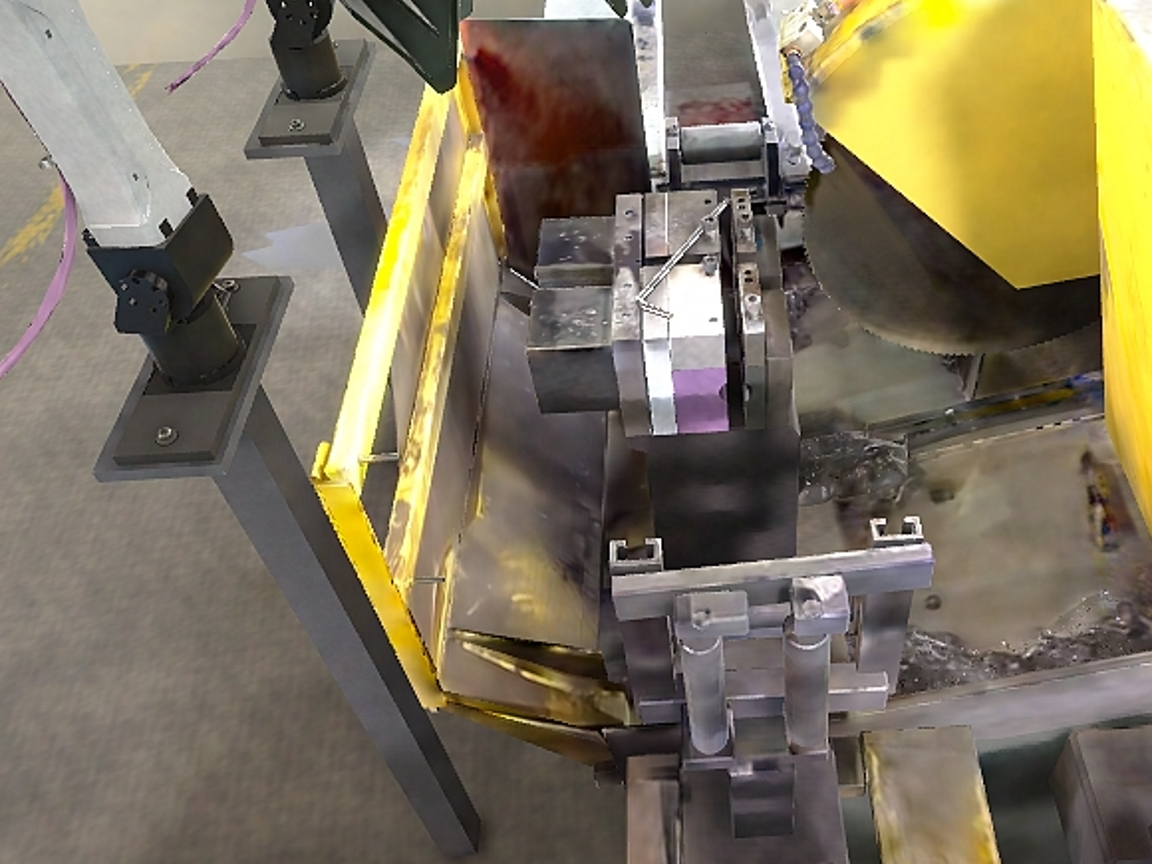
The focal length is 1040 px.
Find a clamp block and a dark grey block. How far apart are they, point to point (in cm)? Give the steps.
Clamp block: pixel (686, 336), depth ~ 99.7 cm
Dark grey block: pixel (586, 372), depth ~ 104.0 cm
Offset in the image plane ~ 10.6 cm
Depth offset = 104.0 - 99.7 = 4.3 cm
Distance = sqrt(offset in the image plane**2 + depth offset**2) = sqrt(10.6**2 + 4.3**2) = 11.4 cm
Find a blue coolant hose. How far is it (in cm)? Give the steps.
Pixel: (825, 167)
Edges: (787, 53), (824, 172)
Apparent size = sqrt((824 - 787)**2 + (172 - 53)**2) = 125 px
Actual size ~ 10.7 cm
Depth = focal length * actual size / apparent size = 1040 * 10.7 / 125 = 89.0 cm
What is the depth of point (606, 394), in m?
1.064
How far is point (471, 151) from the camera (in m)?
1.372
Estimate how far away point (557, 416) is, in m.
1.452
